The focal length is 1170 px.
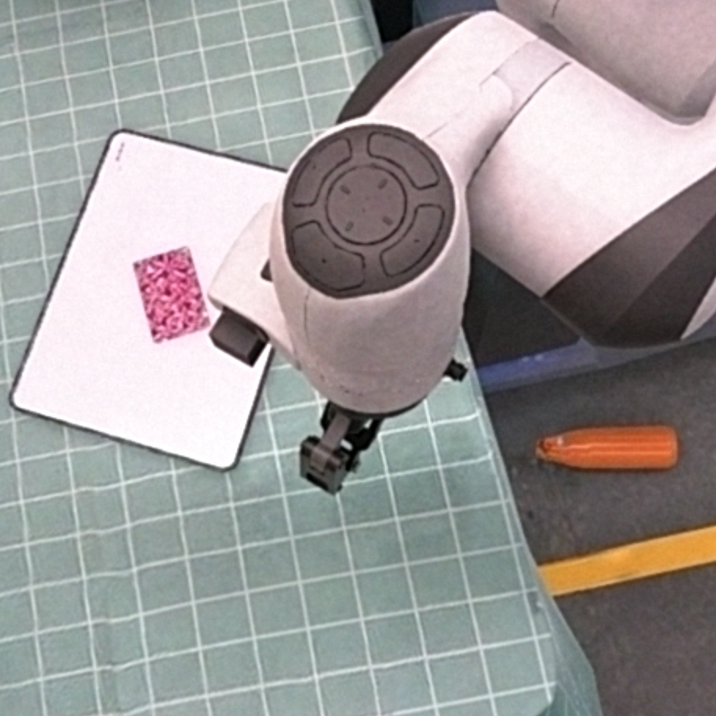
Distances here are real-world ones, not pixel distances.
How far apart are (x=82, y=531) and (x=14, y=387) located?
15.2 centimetres

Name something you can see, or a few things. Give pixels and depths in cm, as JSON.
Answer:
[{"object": "orange bottle", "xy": [638, 454], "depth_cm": 175.7}, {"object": "playing card", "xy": [168, 273], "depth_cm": 111.1}]

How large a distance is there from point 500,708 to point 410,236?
661mm

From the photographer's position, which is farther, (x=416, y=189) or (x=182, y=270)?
(x=182, y=270)

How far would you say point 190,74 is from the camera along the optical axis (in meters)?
1.175

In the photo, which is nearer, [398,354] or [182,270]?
[398,354]

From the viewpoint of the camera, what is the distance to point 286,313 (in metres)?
0.511

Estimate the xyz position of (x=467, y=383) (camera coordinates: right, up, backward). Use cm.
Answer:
(10.0, -2.3, -108.1)

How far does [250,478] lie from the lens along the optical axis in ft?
3.490

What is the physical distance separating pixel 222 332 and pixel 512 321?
0.771 metres

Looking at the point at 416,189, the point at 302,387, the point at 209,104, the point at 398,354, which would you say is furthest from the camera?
the point at 209,104

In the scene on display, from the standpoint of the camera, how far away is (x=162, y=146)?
114.9cm

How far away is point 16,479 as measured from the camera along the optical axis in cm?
107.0

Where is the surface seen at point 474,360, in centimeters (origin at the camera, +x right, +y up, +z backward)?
(14.8, -0.2, -149.2)

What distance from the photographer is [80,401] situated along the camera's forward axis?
1083mm

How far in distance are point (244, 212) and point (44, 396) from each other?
25.8 cm

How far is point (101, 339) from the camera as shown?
109.8 centimetres

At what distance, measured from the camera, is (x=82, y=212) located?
1.132 m
